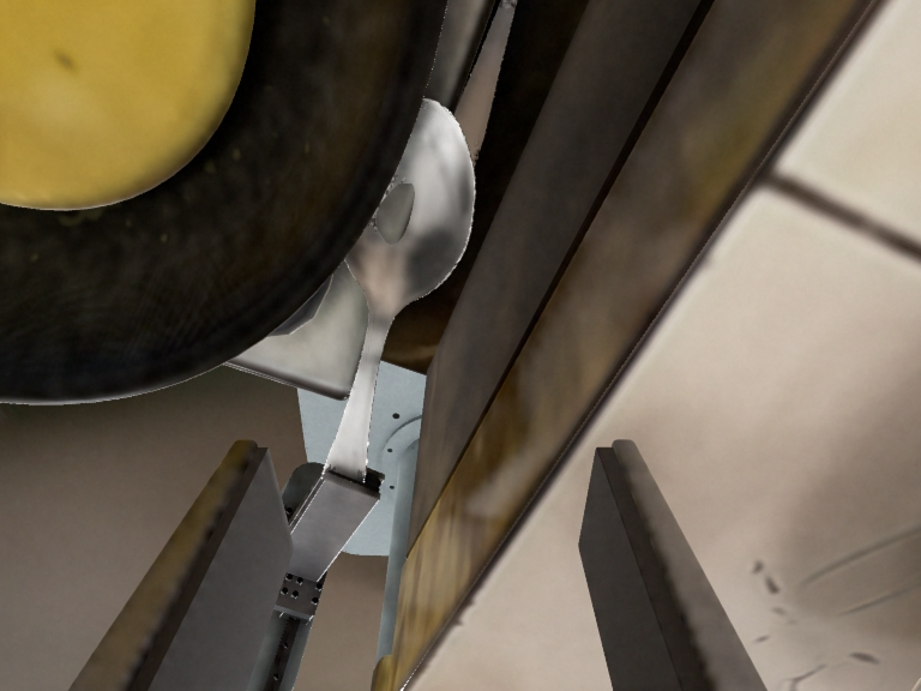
[request] pixel x=417, y=607 relative to the jaws, all three axes please
Measure in cm. Roughly is fine. Don't use digits.
[reply] one centimetre to the left, then ten centimetres down, then four centimetres forward
[request] Based on this wrist cam shot, is pixel x=601, y=92 left of where the TCP is now?
[reply] no
[request] alignment move for pixel x=872, y=77, in cm? Roughly is fine. Don't use digits.
[reply] seven centimetres to the right, then seven centimetres up
[request] How deep is the silver spoon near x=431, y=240 relative to the fingertips, in the gripper's pointing direction, in cm? Roughly is fine. Don't use digits.
[reply] eleven centimetres
[request] Estimate how much forward motion is left before the fingertips come level with pixel x=601, y=92. Measure in cm. Roughly is fine. Don't use digits.
[reply] thirteen centimetres
[request] To center the gripper's aim on the silver spoon, which vertical direction in the camera picture?
[reply] up
[request] For pixel x=601, y=92, give the up-or-down offset from the gripper's boresight in the wrist image. Measure in cm. Roughly is fine. Don't use digits.
[reply] seven centimetres up
